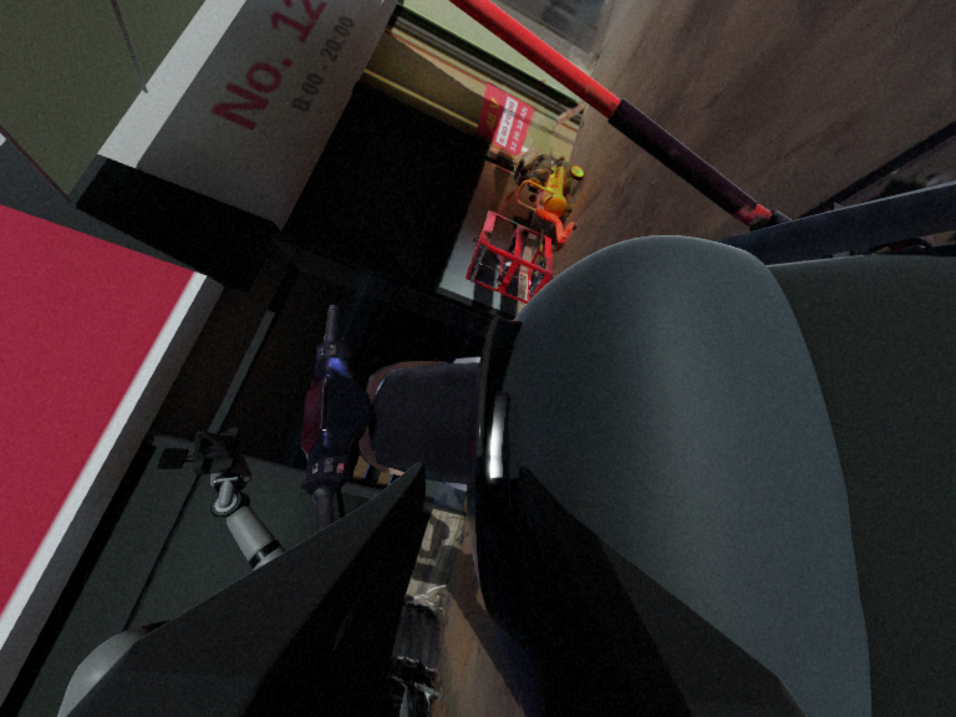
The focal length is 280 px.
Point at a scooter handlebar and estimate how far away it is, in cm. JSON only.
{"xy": [342, 401], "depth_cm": 74.5}
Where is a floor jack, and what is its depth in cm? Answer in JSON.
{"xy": [764, 218], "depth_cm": 63.8}
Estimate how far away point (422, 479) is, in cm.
10.3
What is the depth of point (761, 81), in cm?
104.7
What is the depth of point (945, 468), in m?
0.089
